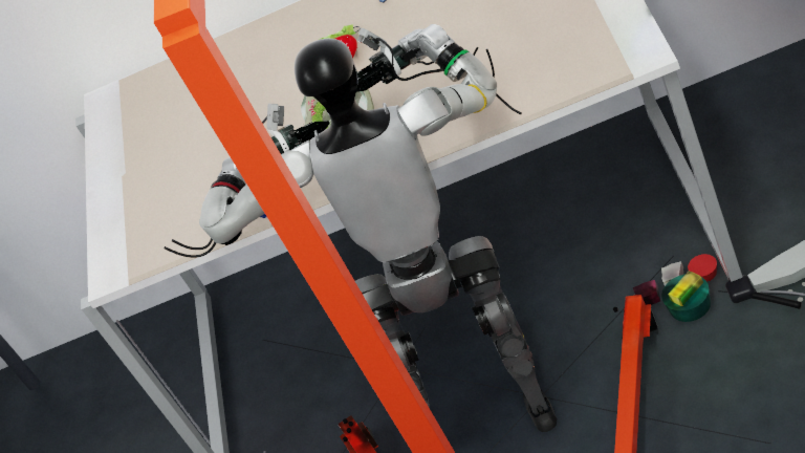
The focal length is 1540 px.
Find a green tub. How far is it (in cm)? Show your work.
Pixel: (692, 298)
Edges: (677, 275), (698, 318)
Apparent span = sqrt((698 - 677)**2 + (318 - 275)**2) = 48 px
Actual span ~ 12.2 cm
Distance = focal length * actual span / apparent span = 1540 * 12.2 / 48 = 391.4 cm
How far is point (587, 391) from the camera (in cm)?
370.8
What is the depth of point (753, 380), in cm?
355.7
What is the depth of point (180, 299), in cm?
447.4
